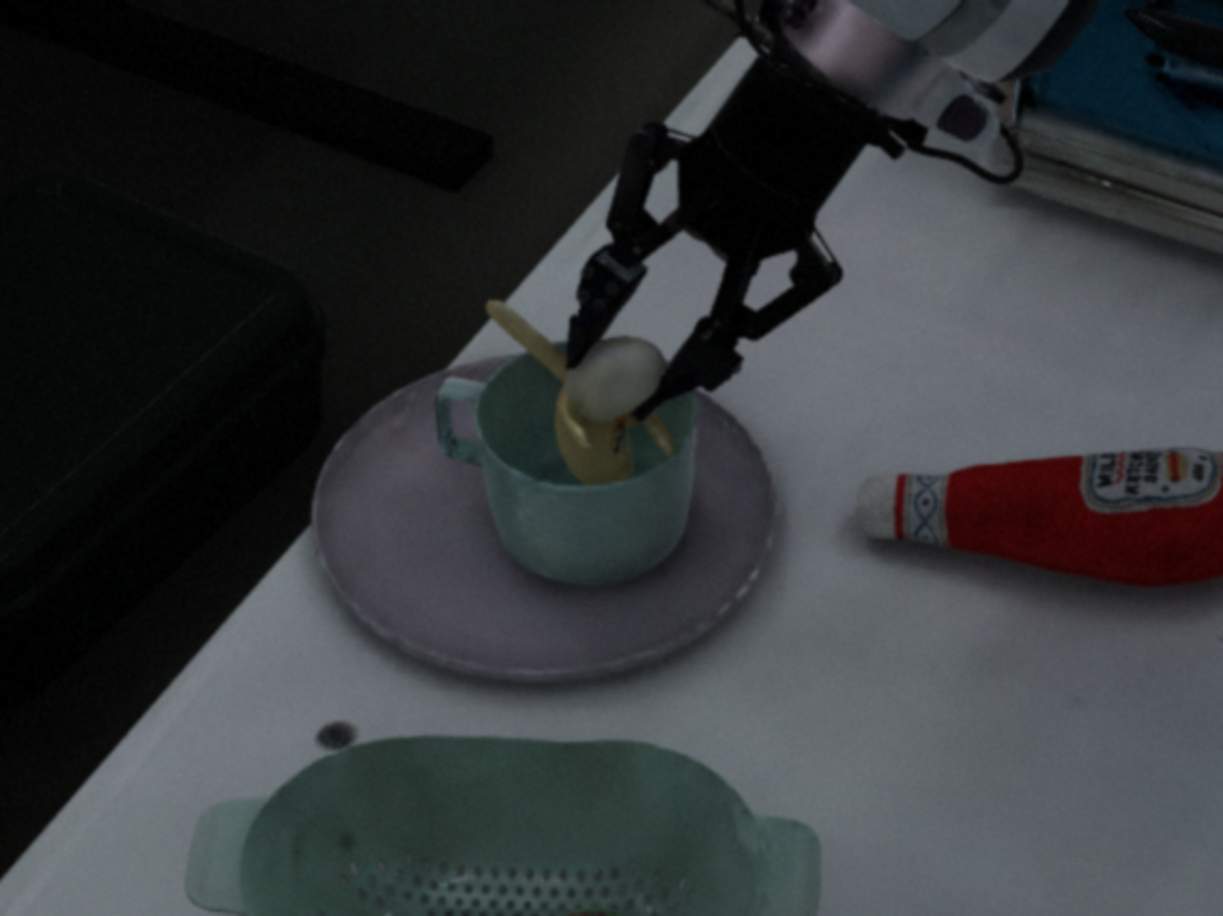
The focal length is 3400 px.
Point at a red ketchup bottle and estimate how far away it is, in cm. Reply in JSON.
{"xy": [1135, 504], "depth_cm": 189.0}
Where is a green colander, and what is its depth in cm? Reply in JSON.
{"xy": [671, 798], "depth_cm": 174.4}
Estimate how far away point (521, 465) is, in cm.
200.2
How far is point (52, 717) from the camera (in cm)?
269.9
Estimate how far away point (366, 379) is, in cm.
296.7
